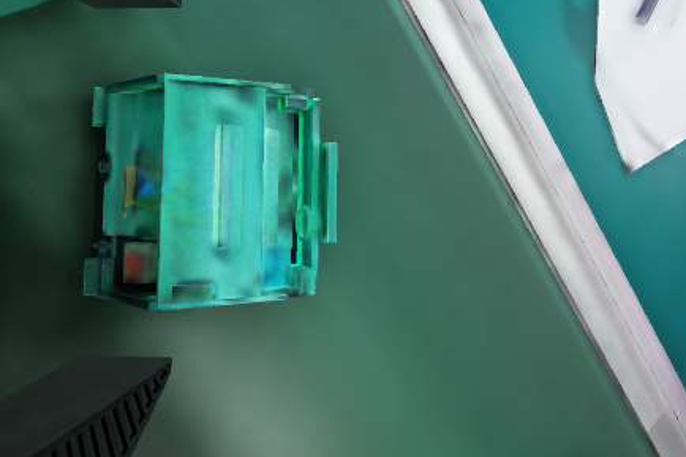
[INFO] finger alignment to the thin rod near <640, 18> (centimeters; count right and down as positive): 20.8, -9.2
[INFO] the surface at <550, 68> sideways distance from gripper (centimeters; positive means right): 15.2
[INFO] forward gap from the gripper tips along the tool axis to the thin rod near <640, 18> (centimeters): 14.4
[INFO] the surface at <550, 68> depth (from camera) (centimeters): 31.4
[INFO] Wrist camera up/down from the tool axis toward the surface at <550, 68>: up
